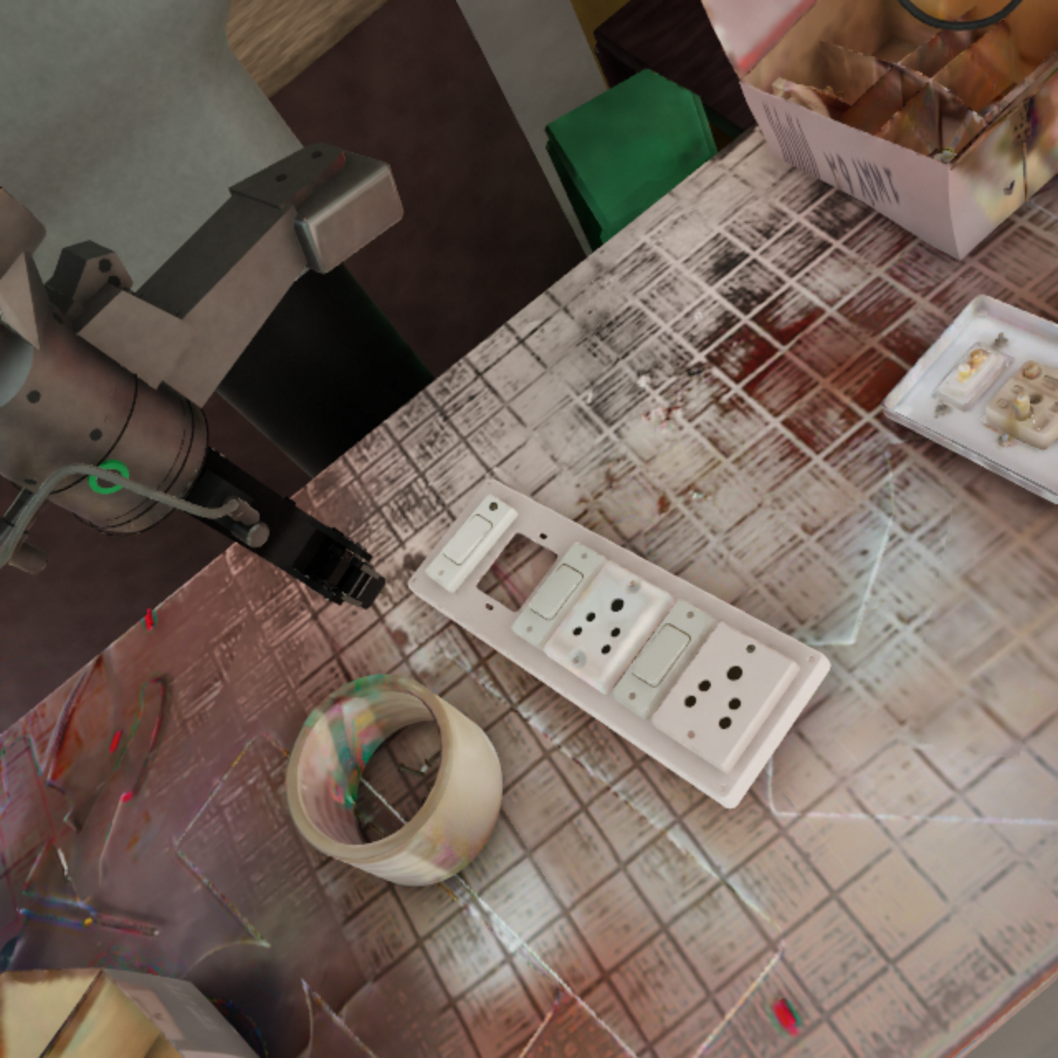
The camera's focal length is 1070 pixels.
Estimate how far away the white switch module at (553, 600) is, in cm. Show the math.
Real size ≈ 5.8 cm
Edge pixels: (525, 640), (591, 549)
Size in the image = √((591 − 525)² + (640 − 549)²) = 112 px
Distance from the camera = focal length × real size / size in the image = 1070 × 5.8 / 112 = 55.4 cm
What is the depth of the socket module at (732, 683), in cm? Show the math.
Real size ≈ 5.7 cm
Edge pixels: (688, 748), (760, 643)
Size in the image = √((760 − 688)² + (748 − 643)²) = 127 px
Distance from the camera = focal length × real size / size in the image = 1070 × 5.7 / 127 = 48.0 cm
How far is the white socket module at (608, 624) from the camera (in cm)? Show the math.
Real size ≈ 5.7 cm
Edge pixels: (573, 673), (643, 578)
Size in the image = √((643 − 573)² + (673 − 578)²) = 118 px
Distance from the camera = focal length × real size / size in the image = 1070 × 5.7 / 118 = 51.7 cm
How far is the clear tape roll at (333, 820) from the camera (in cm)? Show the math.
Real size ≈ 10.8 cm
Edge pixels: (296, 736), (497, 820)
Size in the image = √((497 − 296)² + (820 − 736)²) = 218 px
Distance from the camera = focal length × real size / size in the image = 1070 × 10.8 / 218 = 53.0 cm
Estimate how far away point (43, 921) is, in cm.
60.4
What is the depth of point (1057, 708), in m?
0.45
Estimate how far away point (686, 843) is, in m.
0.48
